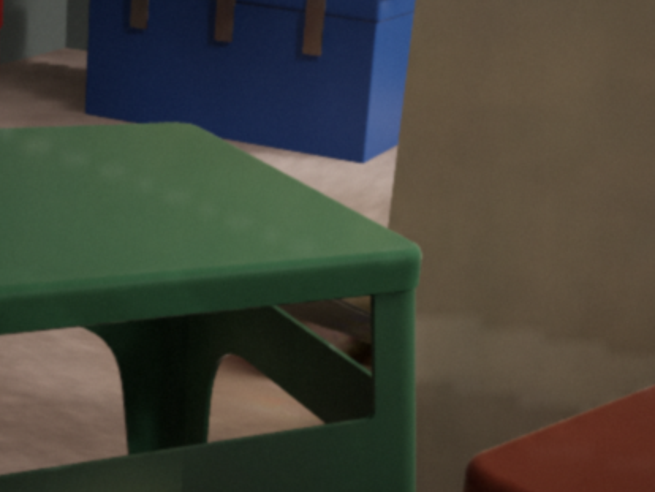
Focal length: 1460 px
Prompt: How far into the scene is the surface at 331,236, counting from the camera?
Response: 84.4 cm.

Prompt: the depth at the surface at 478,345?
Response: 121.5 cm.

Prompt: Which has the larger depth value, the surface at 527,168 or the surface at 35,480?
Response: The surface at 527,168.

Prompt: How long would a straight line from the surface at 177,136 to the surface at 331,236 be?
Response: 24.6 cm.

Prompt: Taking depth into account, what's the distance between the surface at 431,174 and the surface at 527,168?
Response: 8.0 cm.

Prompt: Need depth of the surface at 431,174 from the camera.
Response: 119.0 cm.

